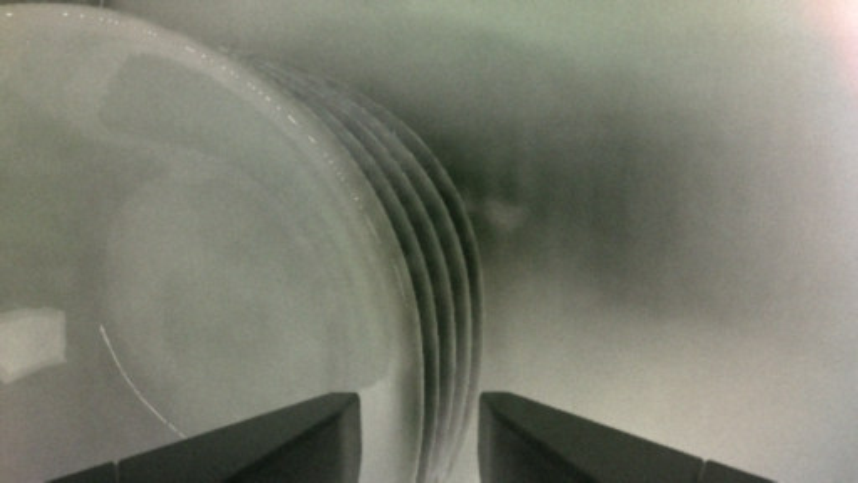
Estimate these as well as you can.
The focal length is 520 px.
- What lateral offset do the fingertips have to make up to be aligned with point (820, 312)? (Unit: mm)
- Right: 83 mm.
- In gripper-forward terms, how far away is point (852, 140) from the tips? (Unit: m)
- Roughly 0.037 m.
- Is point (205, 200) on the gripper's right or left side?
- Left.
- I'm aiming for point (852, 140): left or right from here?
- Right.
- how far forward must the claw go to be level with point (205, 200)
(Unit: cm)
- Roughly 5.0 cm.
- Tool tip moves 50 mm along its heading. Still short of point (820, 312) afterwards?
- No.
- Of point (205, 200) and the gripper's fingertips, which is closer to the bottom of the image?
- The gripper's fingertips.
